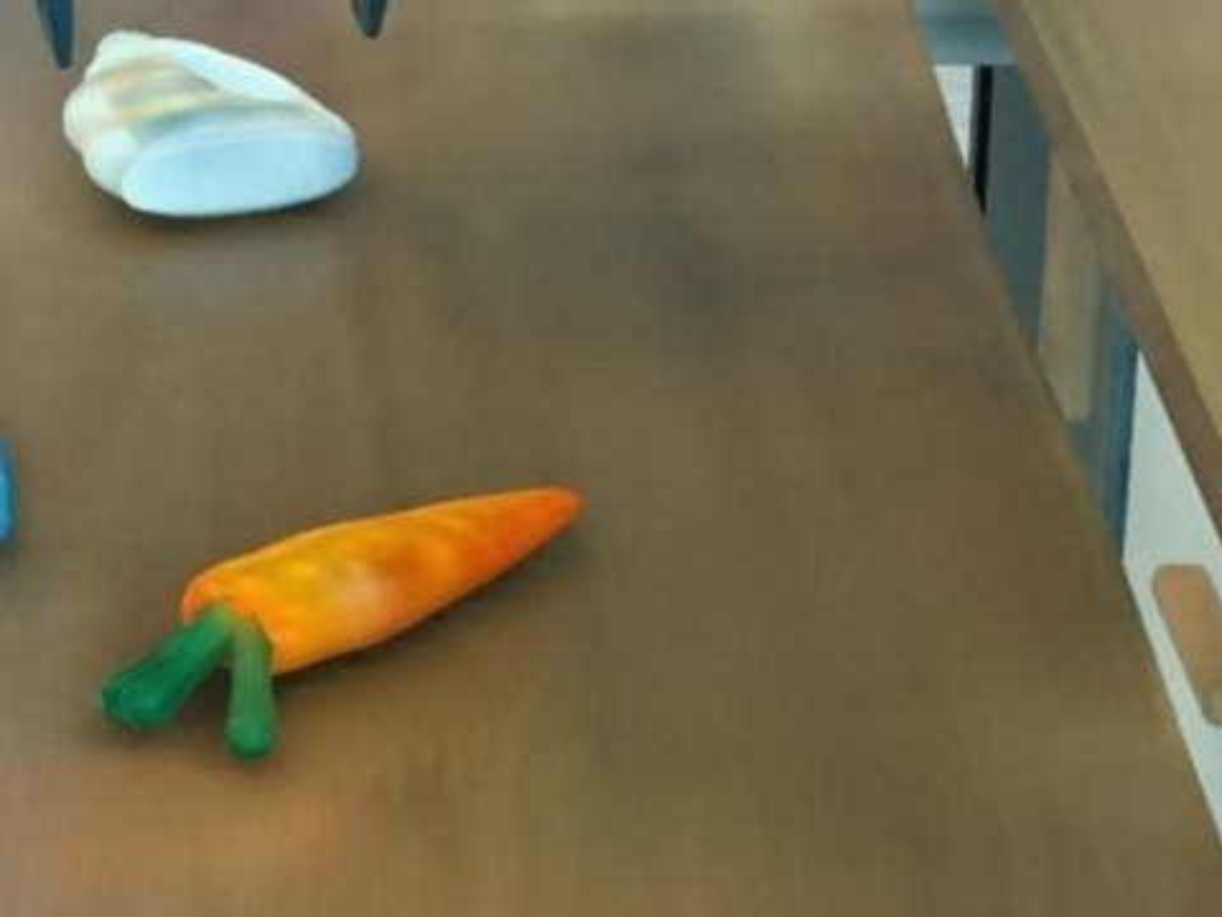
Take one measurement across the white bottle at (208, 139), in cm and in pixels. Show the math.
Actual size ≈ 7.4 cm
Edges: (71, 93), (343, 184)
Apparent size = √((343 - 71)² + (184 - 93)²) = 287 px
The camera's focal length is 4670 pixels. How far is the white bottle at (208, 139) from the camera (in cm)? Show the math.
Distance = focal length · actual size / apparent size = 4670 · 7.4 / 287 = 120.4 cm
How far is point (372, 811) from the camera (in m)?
0.873
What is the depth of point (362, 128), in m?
1.208
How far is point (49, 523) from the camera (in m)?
0.983
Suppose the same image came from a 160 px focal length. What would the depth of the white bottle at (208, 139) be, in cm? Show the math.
Distance = focal length · actual size / apparent size = 160 · 7.4 / 287 = 4.1 cm
